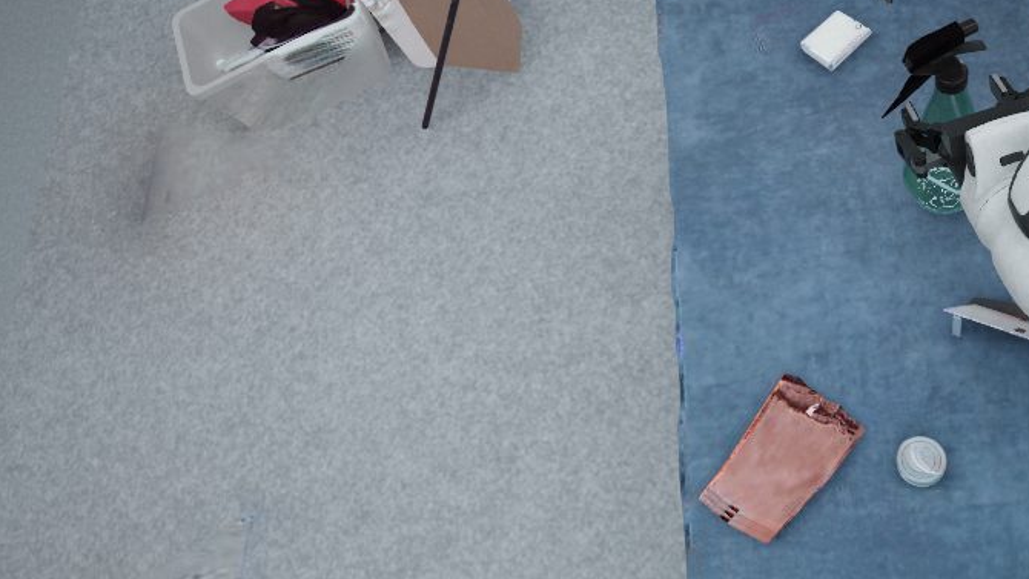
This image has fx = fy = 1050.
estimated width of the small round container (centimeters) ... 5.3
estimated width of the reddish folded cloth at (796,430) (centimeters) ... 10.4
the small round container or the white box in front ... small round container
